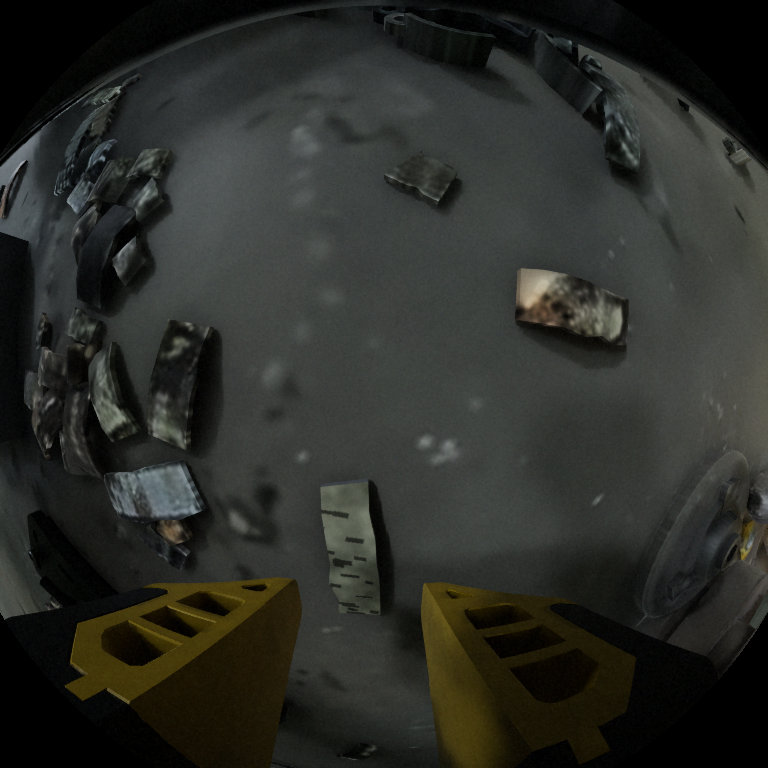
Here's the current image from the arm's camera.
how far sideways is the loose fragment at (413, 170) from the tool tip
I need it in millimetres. Best guess: 17 mm right.
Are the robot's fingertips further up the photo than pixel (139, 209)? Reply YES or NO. NO.
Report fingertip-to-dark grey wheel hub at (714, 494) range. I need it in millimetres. I'd put it at 188 mm.
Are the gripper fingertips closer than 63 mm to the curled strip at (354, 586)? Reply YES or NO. YES
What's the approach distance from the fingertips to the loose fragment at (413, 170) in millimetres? Roughly 28 mm ahead of the tips.
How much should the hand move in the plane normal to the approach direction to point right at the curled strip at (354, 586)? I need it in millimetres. To line the gripper up with the curled strip at (354, 586) in its own frame, it should move 4 mm left and 16 mm down.
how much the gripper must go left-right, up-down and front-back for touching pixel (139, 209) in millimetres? It's 95 mm left, 129 mm up and 24 mm forward.
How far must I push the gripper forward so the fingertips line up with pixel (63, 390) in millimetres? I'd say 23 mm.
